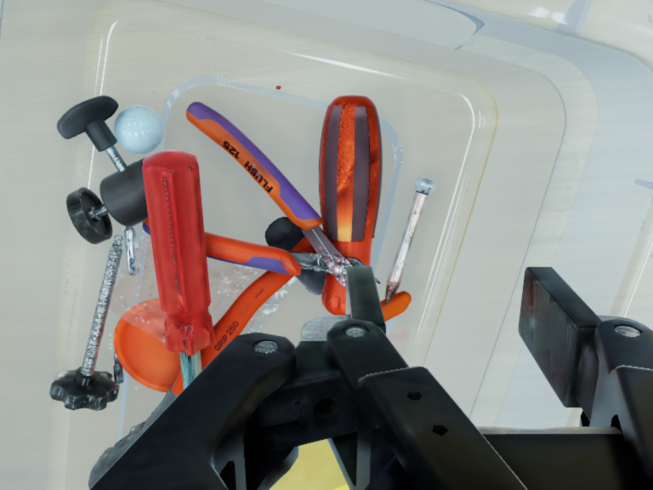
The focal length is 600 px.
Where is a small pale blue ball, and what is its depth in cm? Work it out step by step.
Location: (143, 128)
Opposite edges: (113, 129), (164, 129)
Size in pixels = 164 - 113 = 51 px
Real size ≈ 2.4 cm
Depth = focal length * real size / size in pixels = 600 * 2.4 / 51 = 28.2 cm
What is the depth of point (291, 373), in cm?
11.8
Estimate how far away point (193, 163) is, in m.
0.28
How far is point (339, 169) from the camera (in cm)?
28.9
